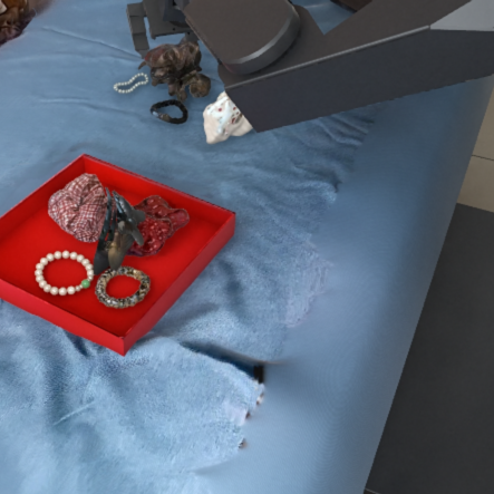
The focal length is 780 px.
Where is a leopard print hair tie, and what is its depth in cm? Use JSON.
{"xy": [100, 282], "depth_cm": 88.9}
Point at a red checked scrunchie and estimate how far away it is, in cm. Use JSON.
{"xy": [75, 207], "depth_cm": 94.3}
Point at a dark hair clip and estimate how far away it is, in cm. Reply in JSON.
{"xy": [133, 218], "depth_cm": 89.9}
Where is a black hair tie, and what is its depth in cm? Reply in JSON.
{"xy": [158, 104], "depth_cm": 117.0}
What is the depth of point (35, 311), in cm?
86.8
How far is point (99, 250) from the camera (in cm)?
89.8
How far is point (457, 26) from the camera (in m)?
0.599
